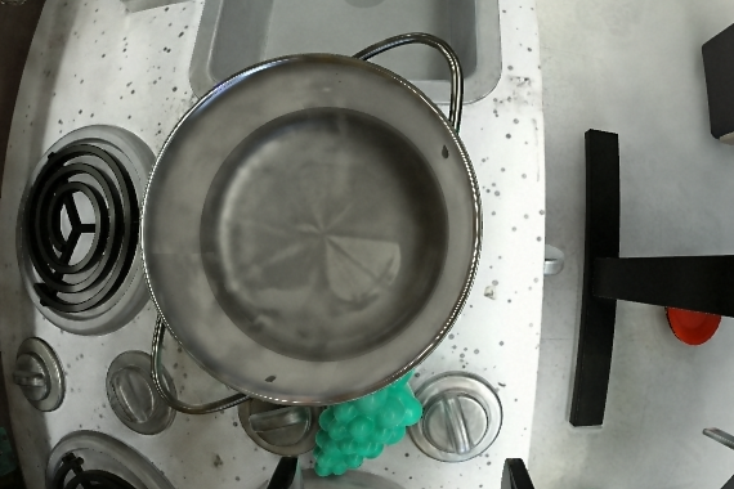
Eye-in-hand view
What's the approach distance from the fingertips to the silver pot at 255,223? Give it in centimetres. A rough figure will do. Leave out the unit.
6
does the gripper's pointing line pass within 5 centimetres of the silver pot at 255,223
no
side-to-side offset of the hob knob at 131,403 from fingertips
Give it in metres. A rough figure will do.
left by 0.16
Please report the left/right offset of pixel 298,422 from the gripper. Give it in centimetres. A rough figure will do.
left by 6
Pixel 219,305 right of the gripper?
no
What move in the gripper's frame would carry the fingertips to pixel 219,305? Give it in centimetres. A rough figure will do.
left by 9, up by 5, forward by 4
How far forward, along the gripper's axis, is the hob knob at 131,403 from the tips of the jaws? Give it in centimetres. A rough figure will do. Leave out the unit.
4
